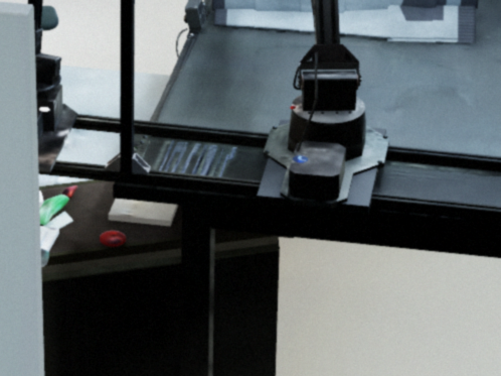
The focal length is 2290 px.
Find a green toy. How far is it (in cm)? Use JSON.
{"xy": [47, 212], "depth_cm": 401.0}
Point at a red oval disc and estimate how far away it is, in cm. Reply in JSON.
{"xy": [117, 237], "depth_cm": 394.9}
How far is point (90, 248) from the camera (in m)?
3.947
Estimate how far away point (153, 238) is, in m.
3.978
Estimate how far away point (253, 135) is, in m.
3.929
